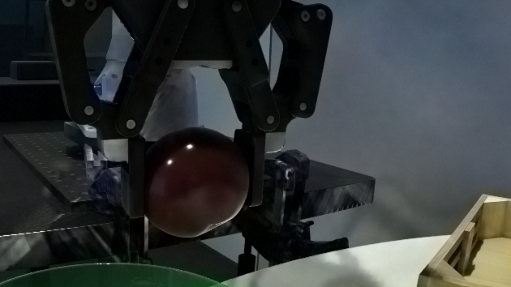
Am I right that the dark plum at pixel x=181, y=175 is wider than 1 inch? yes
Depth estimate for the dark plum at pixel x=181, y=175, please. 8.7 inches
